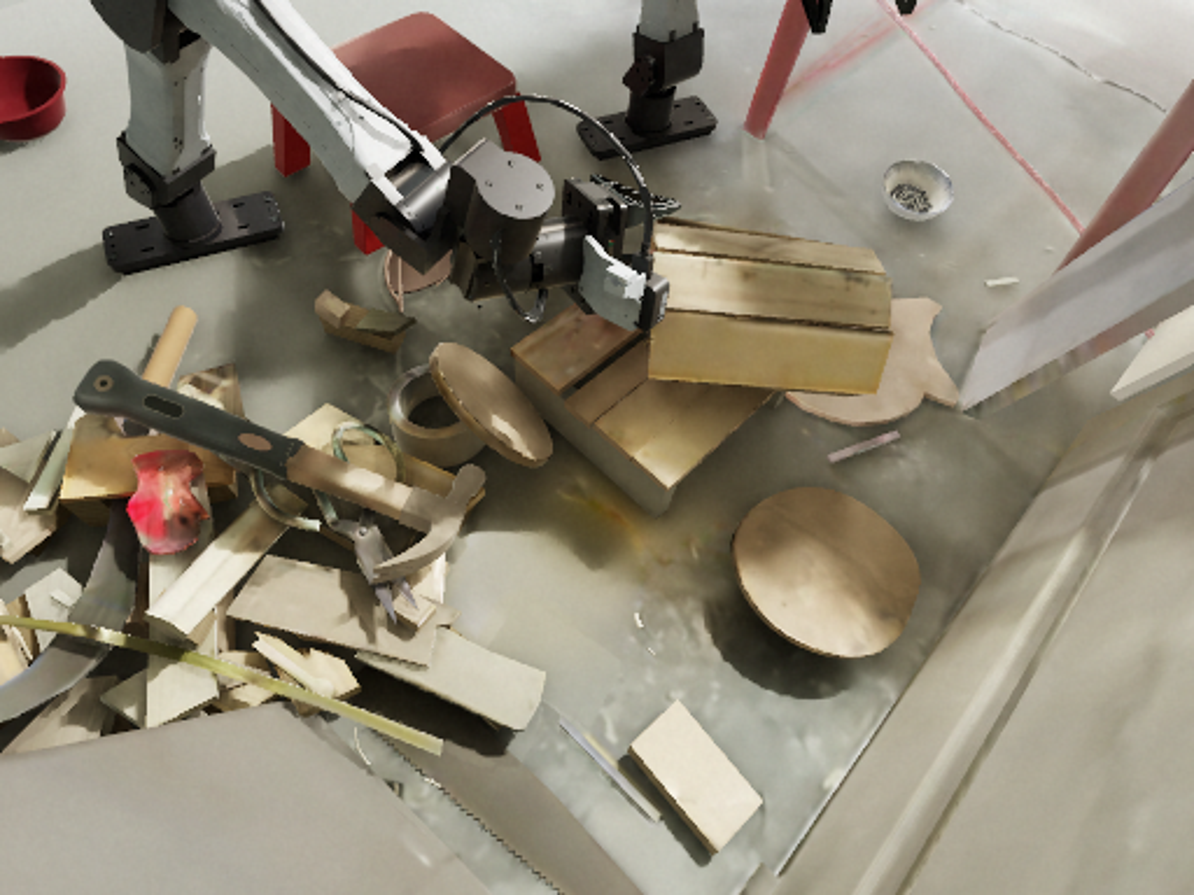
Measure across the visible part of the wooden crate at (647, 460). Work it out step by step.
Physical size ~ 22.0 cm
Opposite edges: (561, 312), (713, 450)
Size in pixels = sqrt((713 - 561)**2 + (450 - 312)**2) = 205 px
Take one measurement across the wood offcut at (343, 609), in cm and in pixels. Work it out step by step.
Physical size ~ 6.1 cm
Opposite edges: (335, 643), (353, 573)
Size in pixels = sqrt((353 - 335)**2 + (643 - 573)**2) = 72 px
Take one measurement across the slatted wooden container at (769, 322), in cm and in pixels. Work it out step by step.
Physical size ~ 14.8 cm
Opposite edges: (763, 389), (777, 235)
Size in pixels = sqrt((777 - 763)**2 + (389 - 235)**2) = 155 px
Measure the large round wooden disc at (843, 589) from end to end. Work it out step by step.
Physical size ~ 17.3 cm
Opposite edges: (758, 504), (894, 640)
Size in pixels = sqrt((894 - 758)**2 + (640 - 504)**2) = 192 px
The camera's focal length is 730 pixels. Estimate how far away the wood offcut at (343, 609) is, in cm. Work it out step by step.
Depth = focal length * physical size / size in pixels = 730 * 6.1 / 72 = 61.8 cm
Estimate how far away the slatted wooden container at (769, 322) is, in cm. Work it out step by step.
Depth = focal length * physical size / size in pixels = 730 * 14.8 / 155 = 69.7 cm
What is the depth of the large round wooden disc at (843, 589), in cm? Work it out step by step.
Depth = focal length * physical size / size in pixels = 730 * 17.3 / 192 = 65.8 cm
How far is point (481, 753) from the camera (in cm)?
62.2
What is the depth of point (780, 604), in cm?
66.9
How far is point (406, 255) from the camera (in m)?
0.590
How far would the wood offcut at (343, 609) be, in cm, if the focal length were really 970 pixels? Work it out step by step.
Depth = focal length * physical size / size in pixels = 970 * 6.1 / 72 = 82.2 cm
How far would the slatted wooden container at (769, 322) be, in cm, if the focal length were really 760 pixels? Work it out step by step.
Depth = focal length * physical size / size in pixels = 760 * 14.8 / 155 = 72.6 cm
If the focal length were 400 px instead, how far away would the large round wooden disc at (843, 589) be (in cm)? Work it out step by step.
Depth = focal length * physical size / size in pixels = 400 * 17.3 / 192 = 36.0 cm
